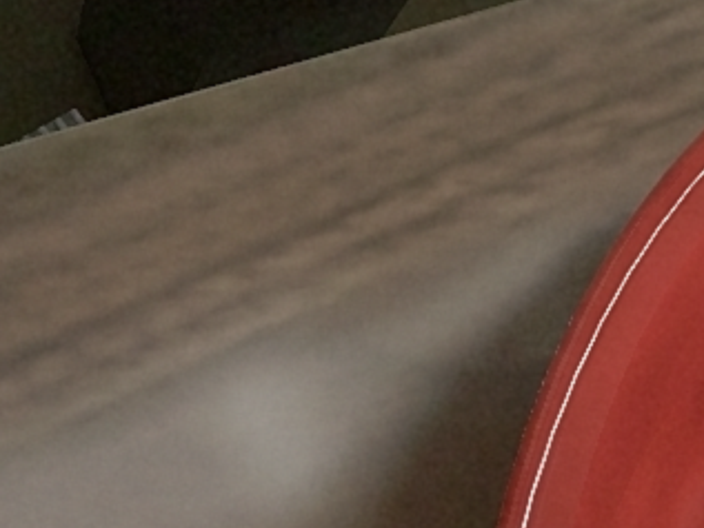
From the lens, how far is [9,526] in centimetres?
13.8

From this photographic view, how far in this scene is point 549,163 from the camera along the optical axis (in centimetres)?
16.7

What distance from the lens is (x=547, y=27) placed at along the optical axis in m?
0.173

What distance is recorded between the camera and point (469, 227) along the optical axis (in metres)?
0.162

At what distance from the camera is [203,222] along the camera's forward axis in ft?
0.501

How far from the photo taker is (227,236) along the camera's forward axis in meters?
0.153

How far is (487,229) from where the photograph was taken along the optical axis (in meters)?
0.162

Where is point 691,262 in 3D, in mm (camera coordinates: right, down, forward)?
(32, 0, 128)

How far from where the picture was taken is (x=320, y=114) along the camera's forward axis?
0.160m

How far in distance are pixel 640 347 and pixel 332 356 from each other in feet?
0.123

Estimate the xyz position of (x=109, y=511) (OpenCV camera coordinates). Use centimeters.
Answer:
(-2.4, 2.5, 14.1)

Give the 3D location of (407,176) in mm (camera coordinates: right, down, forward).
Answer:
(7, -10, 161)

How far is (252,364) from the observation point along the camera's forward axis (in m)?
0.150
